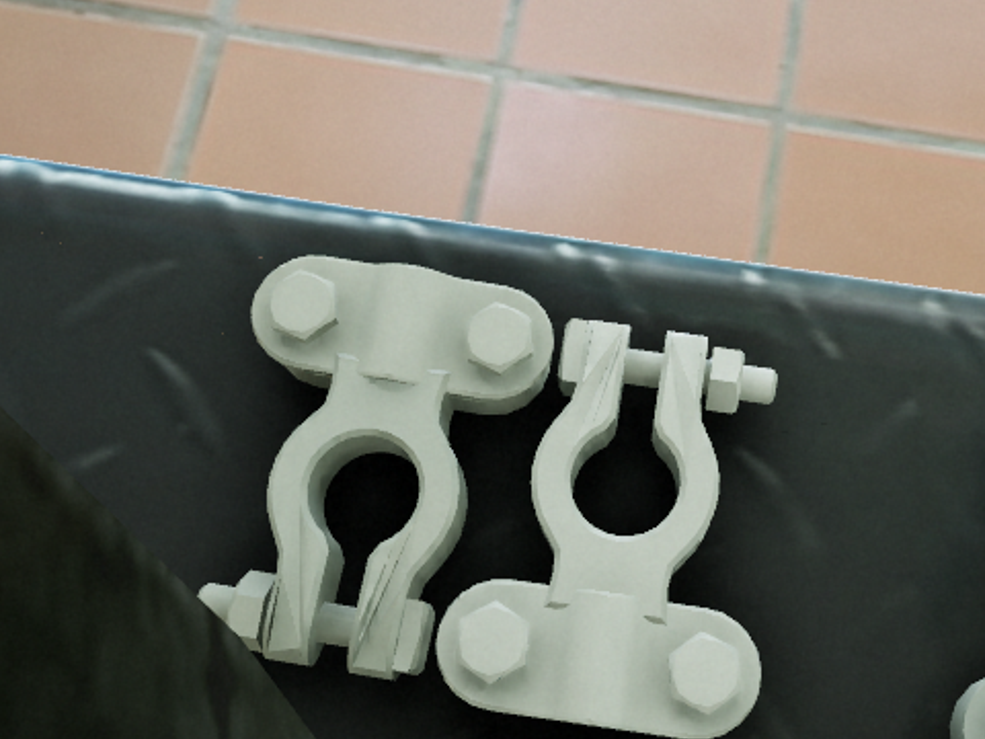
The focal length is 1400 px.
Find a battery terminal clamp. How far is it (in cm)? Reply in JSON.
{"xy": [368, 354], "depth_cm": 21.6}
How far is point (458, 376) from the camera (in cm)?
21.7
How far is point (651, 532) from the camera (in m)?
0.21
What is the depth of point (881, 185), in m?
1.32
